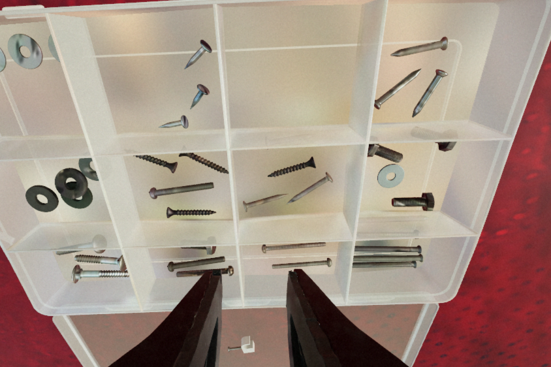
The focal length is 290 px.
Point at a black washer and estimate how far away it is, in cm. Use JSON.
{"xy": [34, 189], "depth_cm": 15.8}
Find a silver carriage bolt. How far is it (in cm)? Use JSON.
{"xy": [106, 260], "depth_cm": 17.7}
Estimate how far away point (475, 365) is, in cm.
24.1
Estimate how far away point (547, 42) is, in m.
0.11
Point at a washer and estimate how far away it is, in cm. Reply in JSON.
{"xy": [399, 171], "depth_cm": 15.5}
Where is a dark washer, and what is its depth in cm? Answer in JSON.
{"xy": [86, 200], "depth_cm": 16.2}
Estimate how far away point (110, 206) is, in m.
0.14
